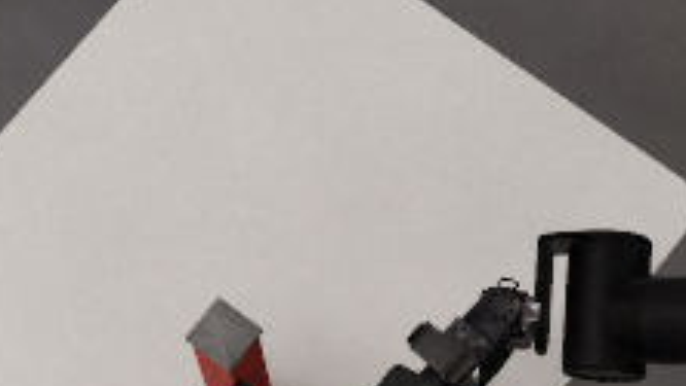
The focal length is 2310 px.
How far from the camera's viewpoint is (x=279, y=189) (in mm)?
2244

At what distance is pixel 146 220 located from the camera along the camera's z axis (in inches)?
88.09

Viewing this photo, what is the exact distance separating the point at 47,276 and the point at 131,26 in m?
0.275

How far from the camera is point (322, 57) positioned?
2.295m

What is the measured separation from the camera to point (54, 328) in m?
2.200

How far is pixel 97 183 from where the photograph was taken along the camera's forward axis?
7.394 feet

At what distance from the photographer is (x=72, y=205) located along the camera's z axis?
2.246 metres

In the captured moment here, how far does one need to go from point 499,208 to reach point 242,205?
248mm

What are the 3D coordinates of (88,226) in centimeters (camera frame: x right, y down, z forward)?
(-24.8, 3.3, 223.7)

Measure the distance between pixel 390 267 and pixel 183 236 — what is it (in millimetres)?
203

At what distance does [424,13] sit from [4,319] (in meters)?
0.515

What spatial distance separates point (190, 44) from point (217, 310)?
45.4cm

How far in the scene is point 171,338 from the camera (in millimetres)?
2192

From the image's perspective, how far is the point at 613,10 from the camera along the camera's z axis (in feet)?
10.438

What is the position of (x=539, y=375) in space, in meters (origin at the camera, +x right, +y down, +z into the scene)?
(0.185, 0.171, 2.165)

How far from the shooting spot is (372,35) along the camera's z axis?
2.302m

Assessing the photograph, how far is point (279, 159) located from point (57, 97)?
232 mm

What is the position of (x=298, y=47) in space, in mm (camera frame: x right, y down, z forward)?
(-45, -144, 2300)
